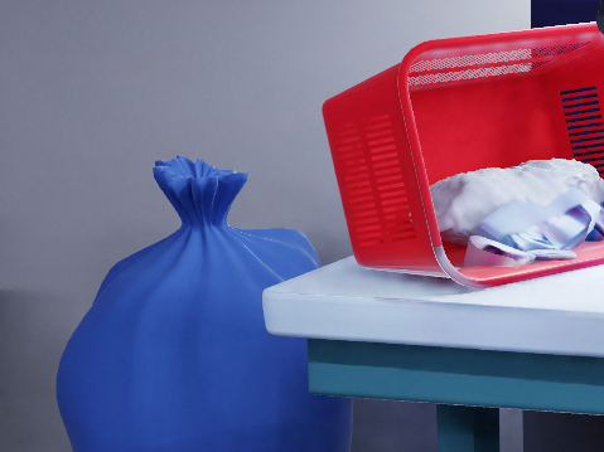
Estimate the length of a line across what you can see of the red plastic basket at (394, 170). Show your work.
Actual size ≈ 34.4 cm
Opposite edges: (492, 32), (543, 276)
Size in pixels = √((543 − 492)² + (276 − 32)²) = 249 px
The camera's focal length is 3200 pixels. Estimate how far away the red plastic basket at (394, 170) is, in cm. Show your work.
Depth = focal length × actual size / size in pixels = 3200 × 34.4 / 249 = 442.1 cm
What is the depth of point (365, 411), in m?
5.562
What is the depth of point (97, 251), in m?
5.713
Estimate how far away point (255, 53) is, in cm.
552.8
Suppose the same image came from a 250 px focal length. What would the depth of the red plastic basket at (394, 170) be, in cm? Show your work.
Depth = focal length × actual size / size in pixels = 250 × 34.4 / 249 = 34.5 cm
